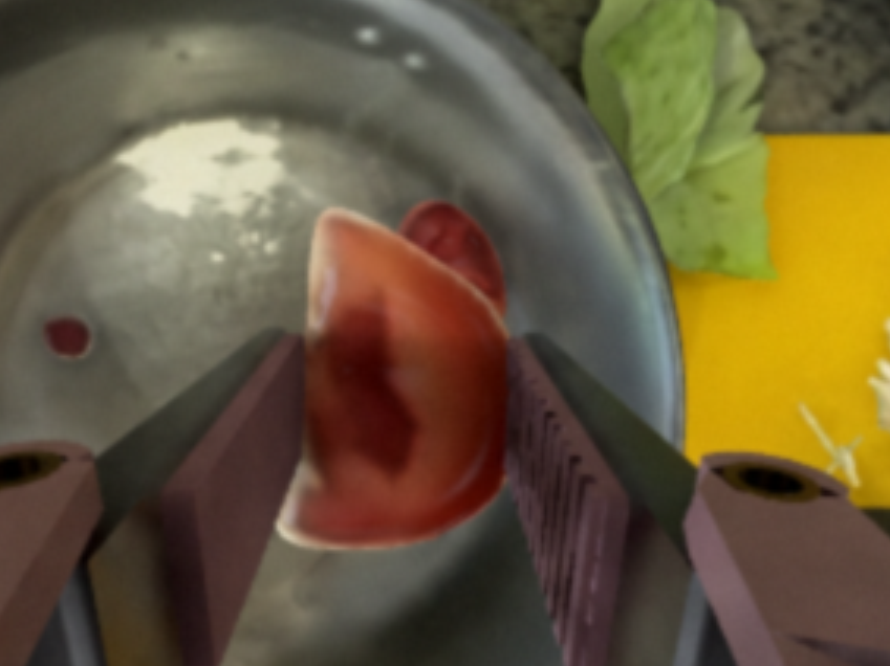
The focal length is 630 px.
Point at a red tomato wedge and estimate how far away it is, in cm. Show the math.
Location: (416, 334)
Edge pixels: (385, 549), (422, 251)
Size in the image = √((422 − 385)² + (549 − 251)²) = 300 px
Actual size ≈ 4.8 cm
Depth = focal length × actual size / size in the image = 630 × 4.8 / 300 = 10.1 cm
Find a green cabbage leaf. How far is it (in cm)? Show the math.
Location: (680, 45)
Edge pixels: (640, 9), (743, 279)
Size in the image = √((743 − 640)² + (279 − 9)²) = 289 px
Actual size ≈ 11.0 cm
Depth = focal length × actual size / size in the image = 630 × 11.0 / 289 = 24.0 cm
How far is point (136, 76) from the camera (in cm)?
20.9
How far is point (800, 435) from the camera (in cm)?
28.6
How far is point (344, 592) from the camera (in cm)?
28.2
